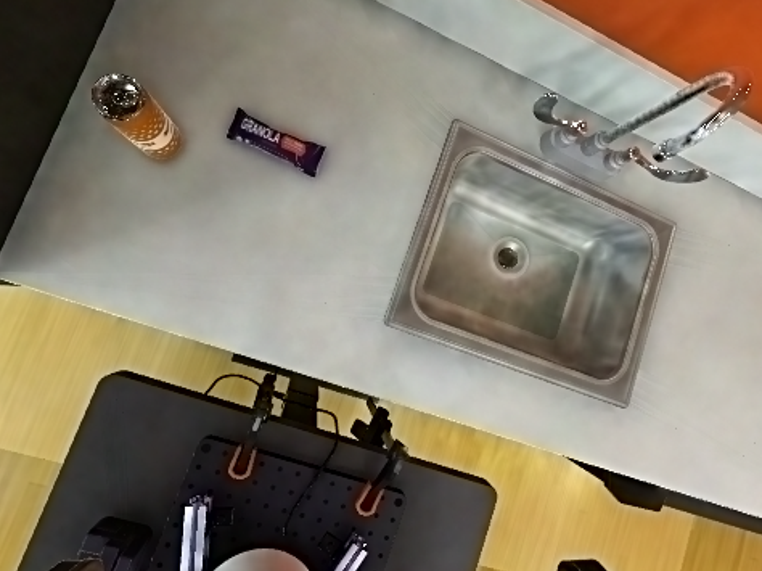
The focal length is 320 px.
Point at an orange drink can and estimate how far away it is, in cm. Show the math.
Position in the image: (119, 90)
Endpoints: (120, 132), (153, 99)
Size in pixels = √((153 - 120)² + (132 - 99)²) = 47 px
True size ≈ 5.4 cm
Depth = focal length × true size / size in pixels = 320 × 5.4 / 47 = 36.8 cm
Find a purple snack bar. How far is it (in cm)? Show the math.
Position in the image: (254, 132)
Endpoints: (231, 122), (319, 162)
Size in pixels = √((319 - 231)² + (162 - 122)²) = 97 px
True size ≈ 13.6 cm
Depth = focal length × true size / size in pixels = 320 × 13.6 / 97 = 44.9 cm
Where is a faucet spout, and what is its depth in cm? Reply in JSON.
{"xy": [740, 94], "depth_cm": 33.2}
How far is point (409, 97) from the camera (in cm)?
52.5
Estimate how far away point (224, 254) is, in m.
0.470
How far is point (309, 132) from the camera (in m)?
0.496
